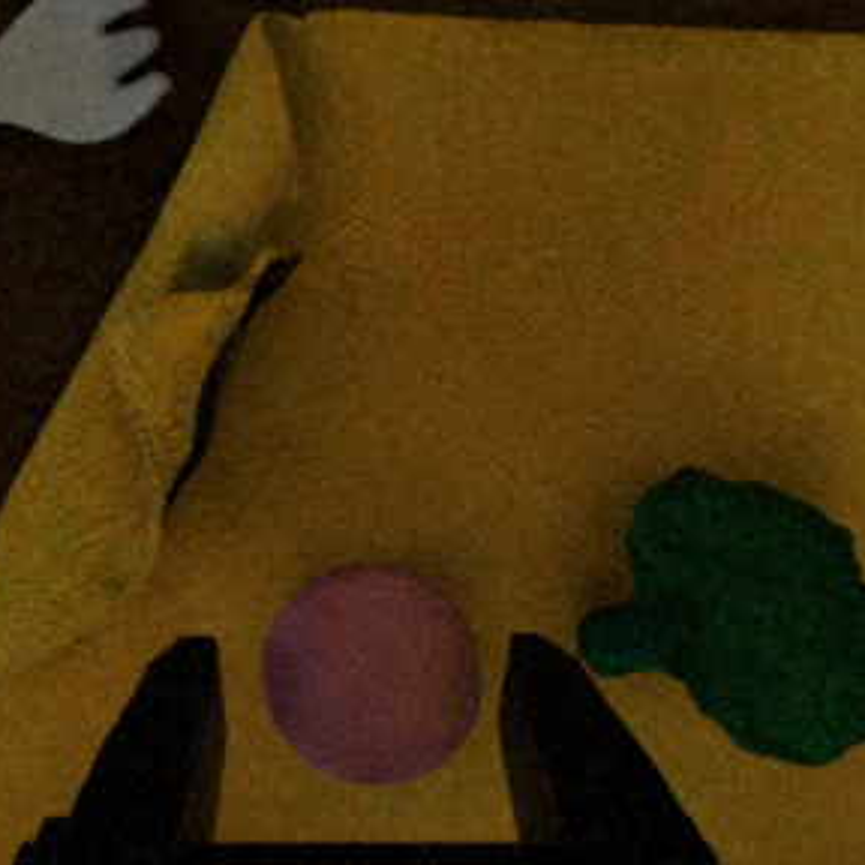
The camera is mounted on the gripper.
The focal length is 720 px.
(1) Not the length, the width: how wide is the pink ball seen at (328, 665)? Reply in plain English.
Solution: The real width of the pink ball seen at (328, 665) is roughly 4.1 cm.
